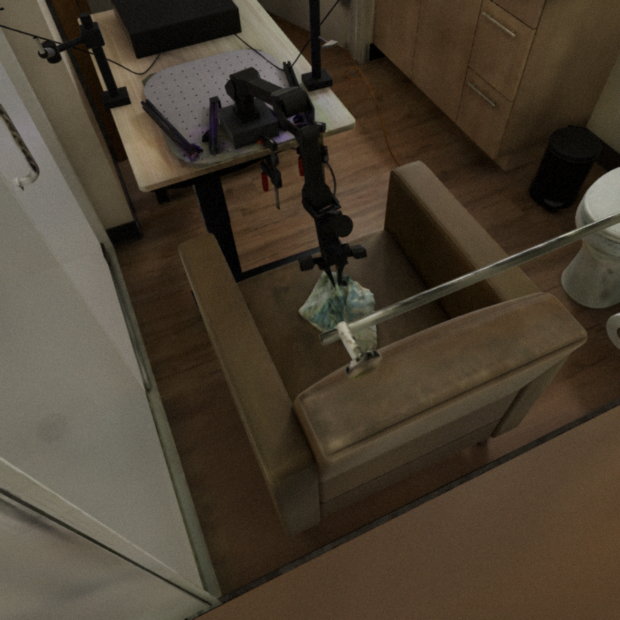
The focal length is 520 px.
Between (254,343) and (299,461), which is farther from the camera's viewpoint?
(254,343)

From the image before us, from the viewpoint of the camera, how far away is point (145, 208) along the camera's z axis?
2489 millimetres

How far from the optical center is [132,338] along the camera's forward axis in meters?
2.040

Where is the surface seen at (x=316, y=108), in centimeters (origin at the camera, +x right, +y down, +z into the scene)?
(2.2, -64.3, 165.5)

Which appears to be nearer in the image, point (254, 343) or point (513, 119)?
point (254, 343)

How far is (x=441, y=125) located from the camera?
9.072 feet

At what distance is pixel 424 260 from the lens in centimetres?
154.6

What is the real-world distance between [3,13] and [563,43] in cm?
198.7

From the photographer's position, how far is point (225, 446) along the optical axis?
179.4 centimetres

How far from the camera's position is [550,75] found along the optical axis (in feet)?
7.104

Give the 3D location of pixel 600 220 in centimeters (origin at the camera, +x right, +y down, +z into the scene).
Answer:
(45.3, -14.0, 81.2)

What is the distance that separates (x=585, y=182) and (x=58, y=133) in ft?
7.534

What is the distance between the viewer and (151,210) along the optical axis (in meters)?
2.480

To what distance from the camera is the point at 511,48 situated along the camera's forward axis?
2.072m

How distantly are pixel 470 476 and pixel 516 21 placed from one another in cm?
169.7

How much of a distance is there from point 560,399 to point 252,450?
110.3 cm
